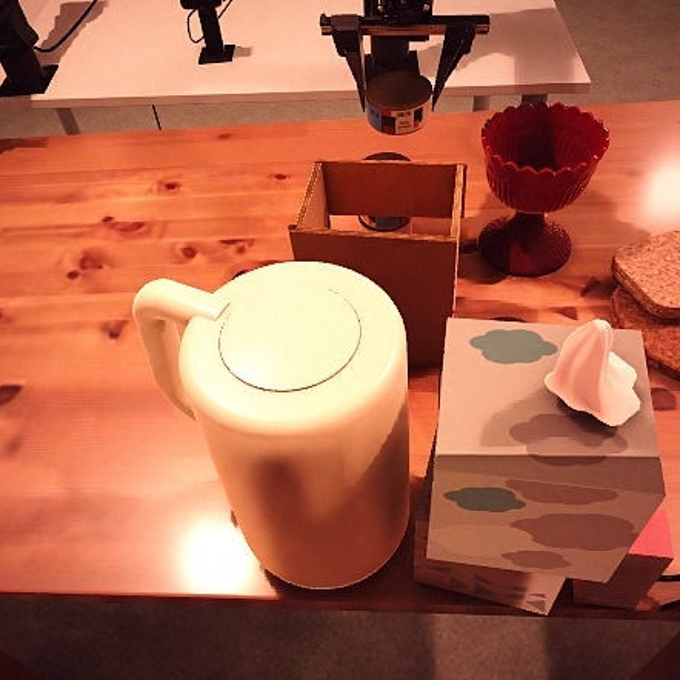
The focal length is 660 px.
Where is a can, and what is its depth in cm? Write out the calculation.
Pixel: (399, 100)
Edges: (366, 103), (430, 103)
Apparent size = 430 - 366 = 64 px
Real size ≈ 6.4 cm
Depth = focal length · real size / apparent size = 660 · 6.4 / 64 = 66.0 cm
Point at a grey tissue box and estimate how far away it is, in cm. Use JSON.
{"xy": [583, 434], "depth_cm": 36.4}
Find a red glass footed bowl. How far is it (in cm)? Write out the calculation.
Pixel: (553, 156)
Edges: (540, 276), (545, 101)
Apparent size = √((545 - 540)² + (276 - 101)²) = 175 px
Real size ≈ 19.2 cm
Depth = focal length · real size / apparent size = 660 · 19.2 / 175 = 72.4 cm
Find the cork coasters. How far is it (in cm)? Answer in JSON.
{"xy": [660, 274], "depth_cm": 70.0}
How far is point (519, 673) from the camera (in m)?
1.190
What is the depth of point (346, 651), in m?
1.243
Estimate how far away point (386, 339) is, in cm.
40.6
